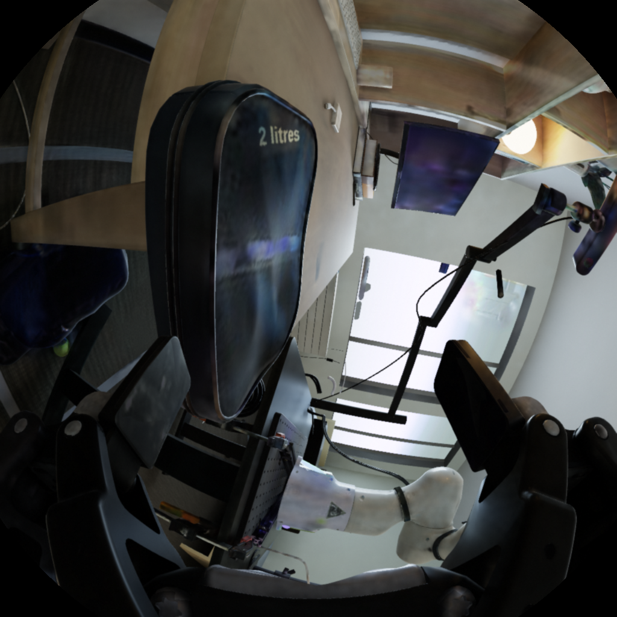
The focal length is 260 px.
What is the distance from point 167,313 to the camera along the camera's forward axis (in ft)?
0.41

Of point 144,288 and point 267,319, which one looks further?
point 144,288

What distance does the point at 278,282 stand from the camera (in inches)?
8.39

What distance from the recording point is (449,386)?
0.232 feet

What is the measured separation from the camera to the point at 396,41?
0.46m

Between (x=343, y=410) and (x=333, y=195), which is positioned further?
(x=343, y=410)

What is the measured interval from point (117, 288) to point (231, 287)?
2.370 ft

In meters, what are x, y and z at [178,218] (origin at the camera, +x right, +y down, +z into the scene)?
(-0.060, -0.042, 0.104)

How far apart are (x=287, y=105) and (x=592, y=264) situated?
1.431 ft

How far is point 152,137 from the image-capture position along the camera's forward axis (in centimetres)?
8.9

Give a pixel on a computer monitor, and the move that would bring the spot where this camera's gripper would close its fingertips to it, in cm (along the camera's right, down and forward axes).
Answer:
(424,167), offset (41.9, -52.6, 67.9)

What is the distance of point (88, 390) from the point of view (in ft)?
1.64

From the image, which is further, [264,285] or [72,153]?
[72,153]

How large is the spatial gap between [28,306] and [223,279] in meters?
0.73

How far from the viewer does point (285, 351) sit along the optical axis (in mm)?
452

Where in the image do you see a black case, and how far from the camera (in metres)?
[199, 239], 0.107 metres

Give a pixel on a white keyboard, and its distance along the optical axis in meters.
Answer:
[352,38], 0.330 meters

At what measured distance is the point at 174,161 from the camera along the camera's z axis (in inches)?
3.67

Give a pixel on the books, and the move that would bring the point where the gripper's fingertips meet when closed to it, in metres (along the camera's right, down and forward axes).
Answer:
(358, 173), offset (0.168, -0.475, 0.693)

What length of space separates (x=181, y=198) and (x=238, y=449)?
4.357ft

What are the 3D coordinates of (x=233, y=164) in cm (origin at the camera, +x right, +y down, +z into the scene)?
(-3.7, -7.0, 10.8)
